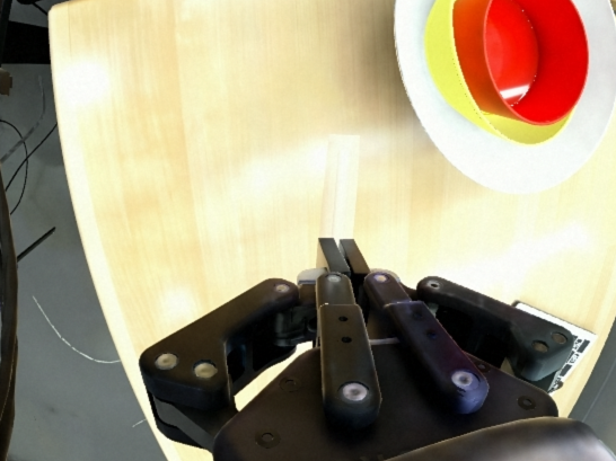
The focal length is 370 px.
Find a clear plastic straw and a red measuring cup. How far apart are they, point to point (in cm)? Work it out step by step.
Clear plastic straw: pixel (345, 185), depth ~ 15.9 cm
Red measuring cup: pixel (538, 60), depth ~ 20.4 cm
Difference across the image ~ 17.4 cm
Depth difference = 20.4 - 15.9 = 4.5 cm
Distance = sqrt(difference across the image**2 + depth difference**2) = sqrt(17.4**2 + 4.5**2) = 18.0 cm
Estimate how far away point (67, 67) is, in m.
0.217
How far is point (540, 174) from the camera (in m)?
0.198
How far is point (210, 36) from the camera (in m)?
0.221
